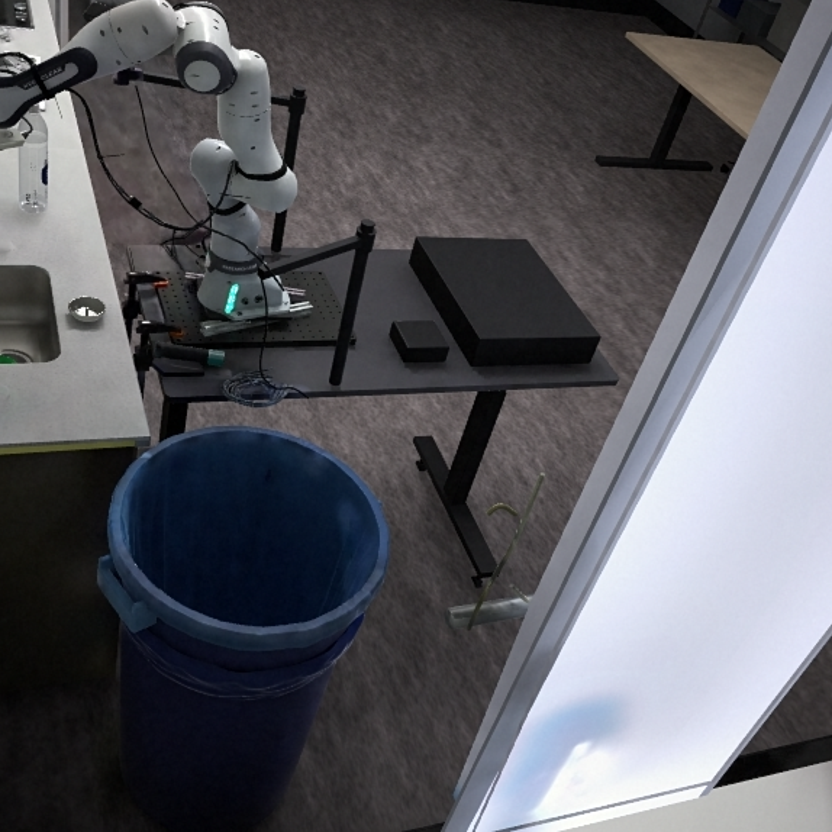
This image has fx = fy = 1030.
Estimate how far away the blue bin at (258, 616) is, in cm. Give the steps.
Actual span ≈ 93.7 cm
Opposite edges: (129, 794), (295, 436)
Span in the image = √((295 - 129)² + (794 - 436)²) = 395 px
Depth = focal length · actual span / span in the image = 1030 · 93.7 / 395 = 244.3 cm
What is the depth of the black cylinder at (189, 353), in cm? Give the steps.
Actual span ≈ 15.7 cm
Opposite edges: (155, 349), (224, 359)
Span in the image = √((224 - 155)² + (359 - 349)²) = 70 px
Depth = focal length · actual span / span in the image = 1030 · 15.7 / 70 = 231.0 cm
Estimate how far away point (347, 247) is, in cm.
211.7
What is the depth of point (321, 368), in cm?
245.8
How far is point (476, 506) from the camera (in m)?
3.483
